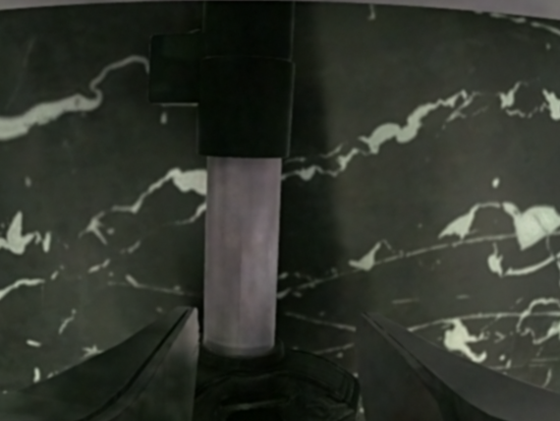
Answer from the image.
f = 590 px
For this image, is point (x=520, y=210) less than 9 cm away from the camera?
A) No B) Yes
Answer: A
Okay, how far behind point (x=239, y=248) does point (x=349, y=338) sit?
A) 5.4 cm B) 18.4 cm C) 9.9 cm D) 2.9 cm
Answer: A
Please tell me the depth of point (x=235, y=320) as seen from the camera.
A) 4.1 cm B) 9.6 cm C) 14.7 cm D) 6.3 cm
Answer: C
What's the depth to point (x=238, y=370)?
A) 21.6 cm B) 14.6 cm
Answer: B
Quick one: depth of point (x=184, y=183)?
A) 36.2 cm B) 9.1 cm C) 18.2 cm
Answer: C
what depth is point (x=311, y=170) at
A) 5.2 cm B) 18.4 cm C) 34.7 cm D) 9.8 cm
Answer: B
